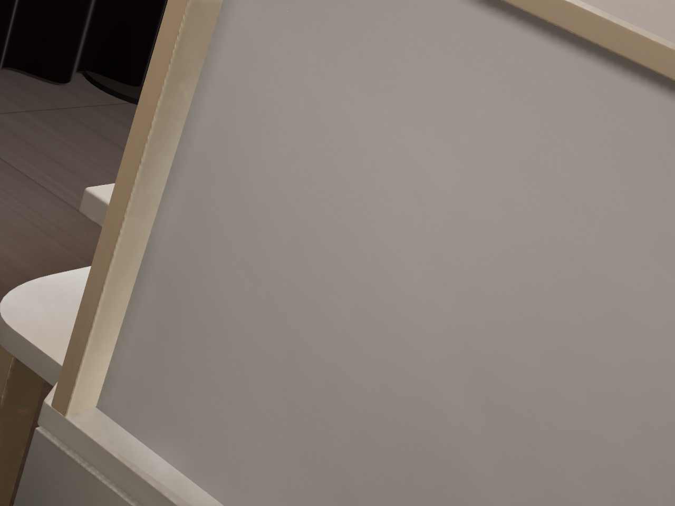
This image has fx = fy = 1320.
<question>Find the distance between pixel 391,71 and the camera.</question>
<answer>around 0.498 m</answer>
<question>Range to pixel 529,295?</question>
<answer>around 0.478 m</answer>
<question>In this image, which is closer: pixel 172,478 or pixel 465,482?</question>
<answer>pixel 465,482</answer>
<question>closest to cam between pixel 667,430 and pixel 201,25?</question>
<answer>pixel 667,430</answer>
